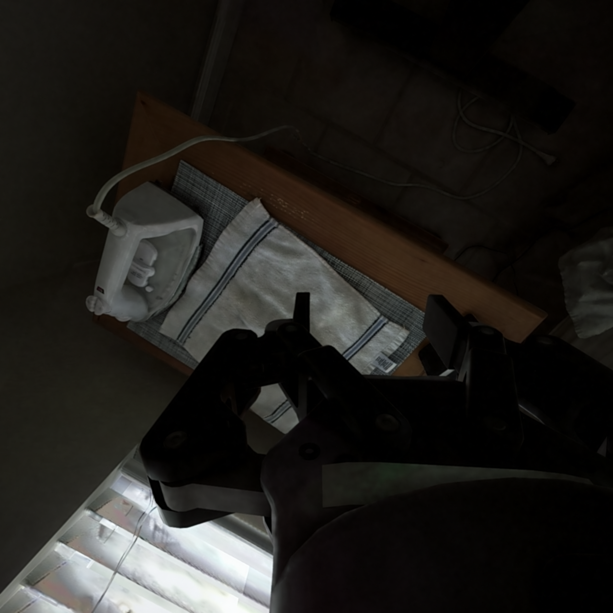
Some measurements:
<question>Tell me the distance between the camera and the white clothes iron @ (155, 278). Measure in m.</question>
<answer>~0.477m.</answer>
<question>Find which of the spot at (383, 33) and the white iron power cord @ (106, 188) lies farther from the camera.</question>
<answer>The spot at (383, 33).</answer>
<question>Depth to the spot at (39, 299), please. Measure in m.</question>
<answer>~0.687m.</answer>
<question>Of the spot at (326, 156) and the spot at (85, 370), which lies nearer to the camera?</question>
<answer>The spot at (85, 370).</answer>
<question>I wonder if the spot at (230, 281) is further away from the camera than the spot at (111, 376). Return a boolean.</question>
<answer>False</answer>
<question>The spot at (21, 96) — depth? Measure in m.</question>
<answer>~0.547m.</answer>
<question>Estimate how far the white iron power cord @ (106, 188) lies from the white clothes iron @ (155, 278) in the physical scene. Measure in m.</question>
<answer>~0.178m.</answer>
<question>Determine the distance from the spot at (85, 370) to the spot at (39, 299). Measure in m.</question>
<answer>~0.233m.</answer>
